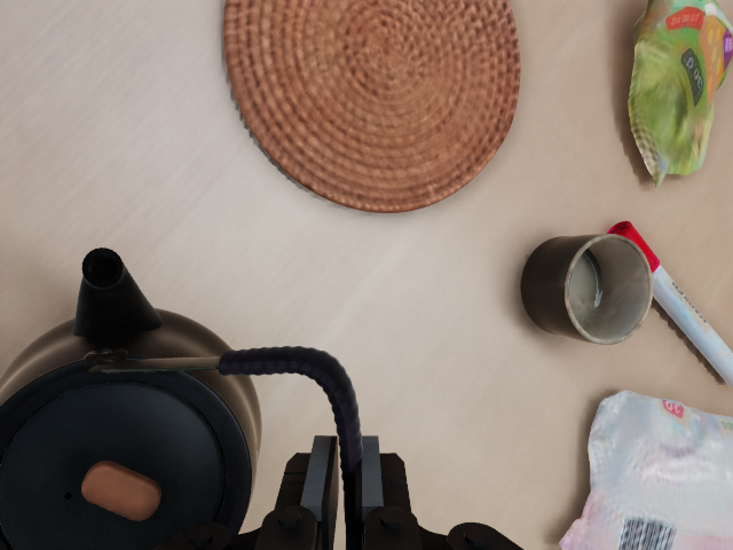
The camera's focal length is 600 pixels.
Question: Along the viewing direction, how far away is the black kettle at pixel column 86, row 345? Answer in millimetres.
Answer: 180mm or so.

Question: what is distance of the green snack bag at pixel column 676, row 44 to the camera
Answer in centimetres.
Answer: Close to 33.3cm.

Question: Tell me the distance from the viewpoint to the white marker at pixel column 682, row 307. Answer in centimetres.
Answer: Close to 36.8cm.

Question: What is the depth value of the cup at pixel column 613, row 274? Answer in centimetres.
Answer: I'd say 34.4cm.

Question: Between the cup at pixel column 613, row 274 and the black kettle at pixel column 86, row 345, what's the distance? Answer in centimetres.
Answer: 27.9cm or so.

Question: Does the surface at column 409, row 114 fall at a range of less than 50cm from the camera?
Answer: yes

